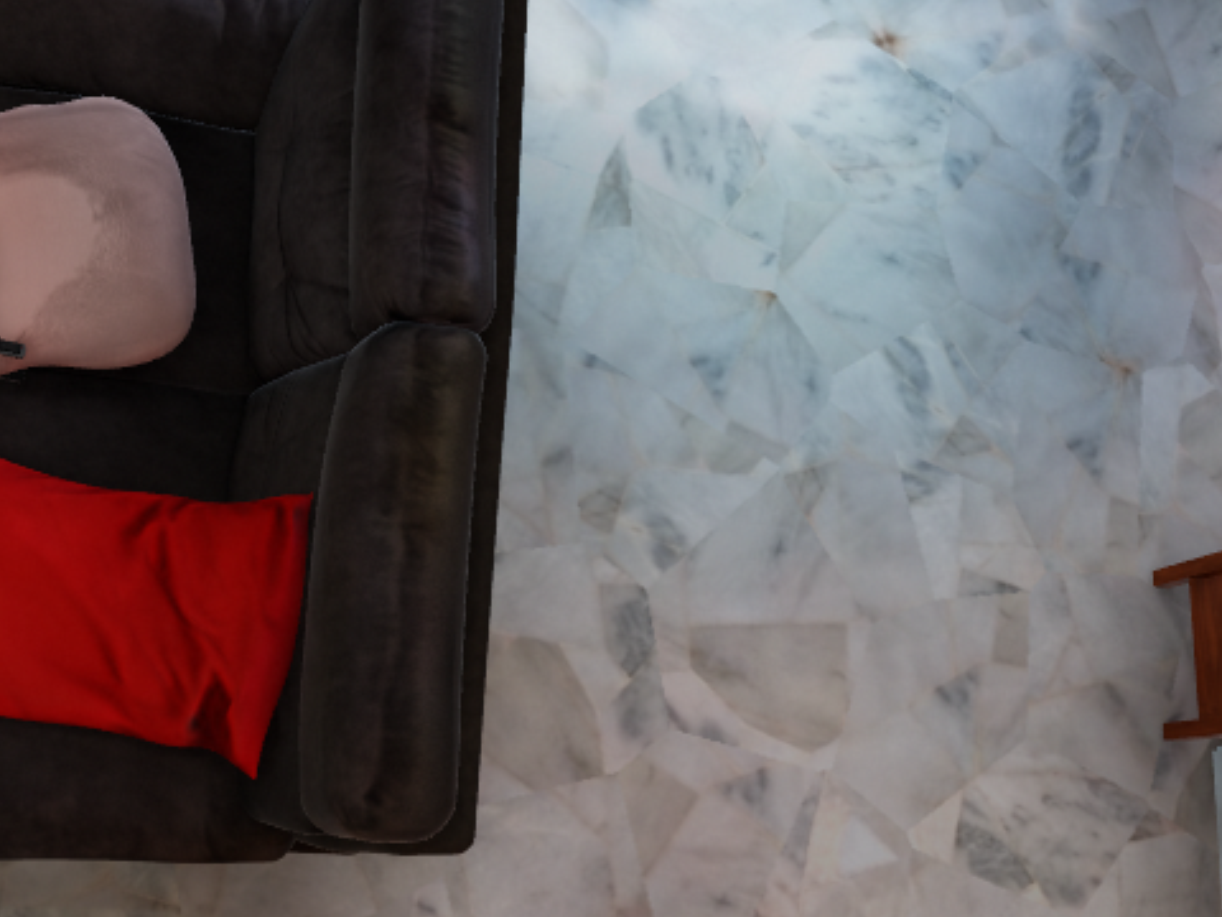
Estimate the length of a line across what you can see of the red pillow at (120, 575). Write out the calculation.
Actual span: about 36.2 cm
Edges: (87, 728), (139, 492)
Span in the image = sqrt((139 - 87)^2 + (728 - 492)^2) = 242 px
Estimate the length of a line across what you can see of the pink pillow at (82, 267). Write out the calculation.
Actual span: about 41.8 cm
Edges: (57, 104), (98, 369)
Span in the image = sqrt((98 - 57)^2 + (369 - 104)^2) = 268 px
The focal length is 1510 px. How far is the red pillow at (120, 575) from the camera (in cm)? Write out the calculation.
Depth = focal length * actual span / span in the image = 1510 * 36.2 / 242 = 225.9 cm
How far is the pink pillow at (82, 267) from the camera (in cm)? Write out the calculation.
Depth = focal length * actual span / span in the image = 1510 * 41.8 / 268 = 235.5 cm
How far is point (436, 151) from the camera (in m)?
2.104
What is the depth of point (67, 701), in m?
2.191
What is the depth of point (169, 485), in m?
2.407
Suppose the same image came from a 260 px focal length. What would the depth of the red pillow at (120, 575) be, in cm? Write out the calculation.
Depth = focal length * actual span / span in the image = 260 * 36.2 / 242 = 38.9 cm
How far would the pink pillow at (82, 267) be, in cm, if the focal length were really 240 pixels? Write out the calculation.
Depth = focal length * actual span / span in the image = 240 * 41.8 / 268 = 37.4 cm
